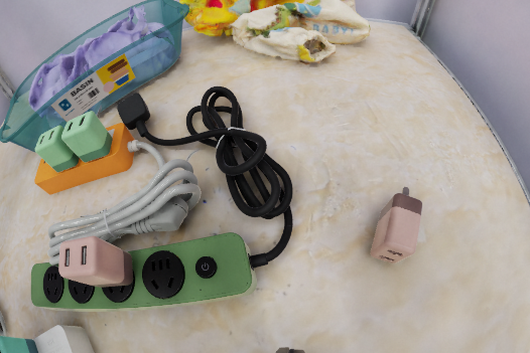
Figure out if the end effector must move up or down in its own image frame to point at the green plug at pixel (97, 144).
A) down B) up
-> B
Up or down in my own frame, to aim at the orange power strip at pixel (110, 163)?
A) up B) down
-> A
sideways move needed to align with the surface at (350, 295)?
A) 4.5 cm to the left B) 4.5 cm to the right
-> B
If the hand keeps moving straight where it points, how far until the fingertips are level with the pink plug at pixel (396, 228)?
A) 8.6 cm B) 18.5 cm C) 40.0 cm
-> A
To grab the orange power strip at pixel (110, 163), do I steer left or right?
A) right B) left
-> B
How far the fingers are from the green power strip at pixel (229, 276)?
A) 4.2 cm B) 8.5 cm
-> B
how far is the green plug at pixel (97, 144) in front of gripper along the direction its pointing
A) 12.1 cm B) 6.3 cm
-> A
Depth estimate for the orange power strip at pixel (110, 163), please.
A) 20.5 cm B) 6.8 cm C) 11.8 cm D) 35.5 cm
-> A
